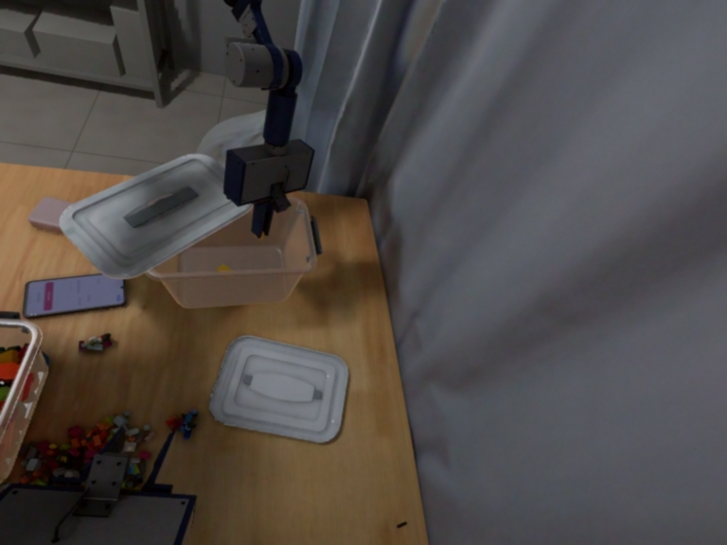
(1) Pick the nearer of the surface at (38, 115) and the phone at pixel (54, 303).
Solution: The phone at pixel (54, 303)
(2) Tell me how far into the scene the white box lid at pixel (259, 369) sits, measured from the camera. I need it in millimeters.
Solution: 796 millimeters
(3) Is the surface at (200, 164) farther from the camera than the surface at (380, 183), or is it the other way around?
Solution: The surface at (380, 183)
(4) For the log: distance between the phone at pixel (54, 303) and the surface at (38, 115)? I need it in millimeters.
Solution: 1698 millimeters
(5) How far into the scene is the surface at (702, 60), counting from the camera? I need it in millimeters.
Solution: 288 millimeters
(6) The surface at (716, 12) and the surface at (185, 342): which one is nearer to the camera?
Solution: The surface at (716, 12)
